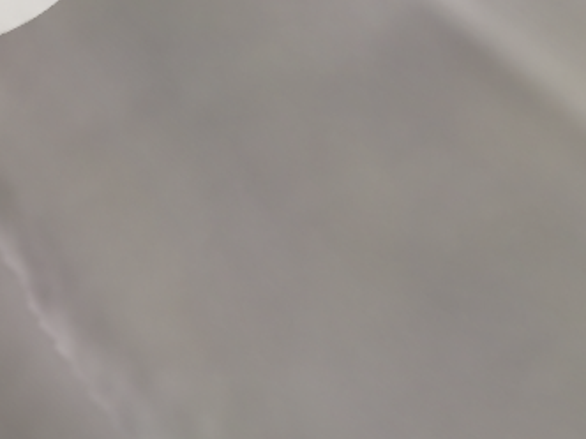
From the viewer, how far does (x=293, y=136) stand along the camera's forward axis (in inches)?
24.08

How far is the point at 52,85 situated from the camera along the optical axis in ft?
2.076

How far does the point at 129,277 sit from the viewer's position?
0.631 metres

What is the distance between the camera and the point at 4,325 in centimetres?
65.2

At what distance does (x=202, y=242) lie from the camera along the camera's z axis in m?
0.621

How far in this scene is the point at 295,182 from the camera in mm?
612

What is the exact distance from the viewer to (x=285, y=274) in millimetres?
614

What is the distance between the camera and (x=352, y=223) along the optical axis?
60.8 cm
